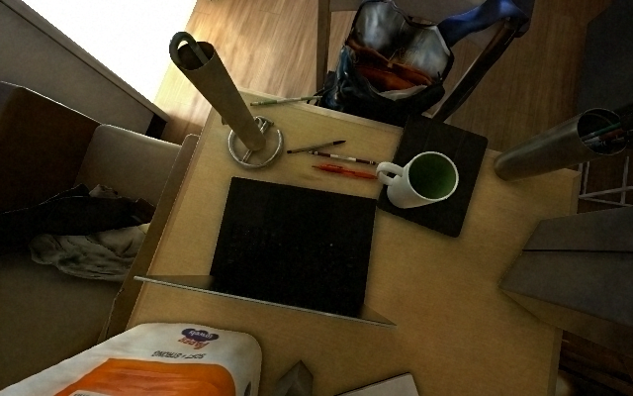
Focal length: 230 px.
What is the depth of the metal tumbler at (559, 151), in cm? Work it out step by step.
True span ~ 7.5 cm
Edges: (553, 127), (564, 168)
Apparent span = sqrt((564 - 553)**2 + (168 - 127)**2) = 42 px
Distance from the camera = focal length * true span / apparent span = 230 * 7.5 / 42 = 41.1 cm
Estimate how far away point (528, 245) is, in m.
0.511
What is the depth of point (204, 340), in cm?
46.1
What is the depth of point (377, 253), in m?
0.533
